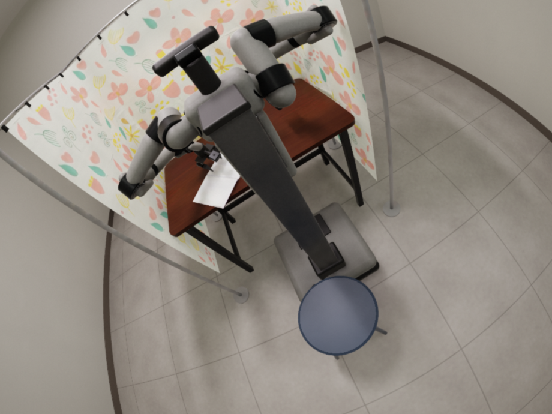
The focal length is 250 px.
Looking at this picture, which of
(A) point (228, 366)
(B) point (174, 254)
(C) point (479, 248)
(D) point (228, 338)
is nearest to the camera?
(C) point (479, 248)

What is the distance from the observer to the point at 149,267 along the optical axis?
212.9cm

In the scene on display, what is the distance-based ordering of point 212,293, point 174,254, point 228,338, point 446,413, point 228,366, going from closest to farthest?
point 446,413 < point 228,366 < point 228,338 < point 212,293 < point 174,254

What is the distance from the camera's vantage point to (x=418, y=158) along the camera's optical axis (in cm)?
158.4

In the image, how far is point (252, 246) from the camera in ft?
5.831

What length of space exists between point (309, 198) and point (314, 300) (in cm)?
95.1

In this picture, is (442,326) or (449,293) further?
(449,293)

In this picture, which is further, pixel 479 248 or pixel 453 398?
pixel 479 248

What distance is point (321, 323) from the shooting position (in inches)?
35.07

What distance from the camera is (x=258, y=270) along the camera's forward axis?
1.657 m

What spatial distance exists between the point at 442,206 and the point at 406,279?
545 millimetres

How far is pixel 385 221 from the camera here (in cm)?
146.8

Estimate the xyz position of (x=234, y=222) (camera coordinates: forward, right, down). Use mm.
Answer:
(1964, -331, 127)

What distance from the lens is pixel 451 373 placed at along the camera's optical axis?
84.8 cm

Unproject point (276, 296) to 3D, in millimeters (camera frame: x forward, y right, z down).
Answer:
(1505, 6, 569)

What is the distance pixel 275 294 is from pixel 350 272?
0.544m

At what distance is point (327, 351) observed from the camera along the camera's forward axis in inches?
32.26

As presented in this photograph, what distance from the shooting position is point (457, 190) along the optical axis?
1.342 metres

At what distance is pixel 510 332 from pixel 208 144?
1905mm

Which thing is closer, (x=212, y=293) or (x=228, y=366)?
(x=228, y=366)

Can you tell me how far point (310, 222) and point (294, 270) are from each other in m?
0.583

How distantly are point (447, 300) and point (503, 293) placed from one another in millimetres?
373

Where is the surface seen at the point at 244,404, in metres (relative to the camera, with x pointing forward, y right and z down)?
(1.179, -0.194, 1.227)
